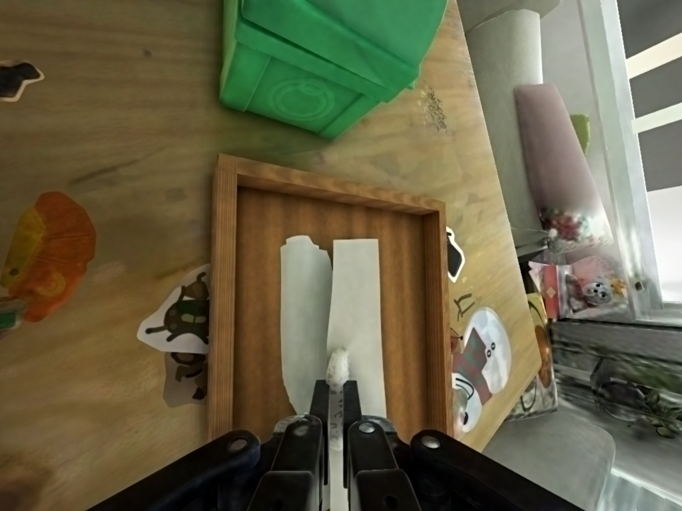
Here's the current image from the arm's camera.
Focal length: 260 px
lens-to-flowered pillow seen at (578, 195) distance = 101 cm
depth reading for the potted plant seen at (627, 393) = 117 cm
depth to the wooden tray wall seen at (444, 413) = 18 cm
direct distance the flowered pillow seen at (578, 195)–the potted plant seen at (627, 393) = 97 cm
point (125, 34) to the plush toy seen at (591, 291) straight line = 168 cm
true distance the wooden tray wall seen at (444, 413) to point (269, 79) = 23 cm
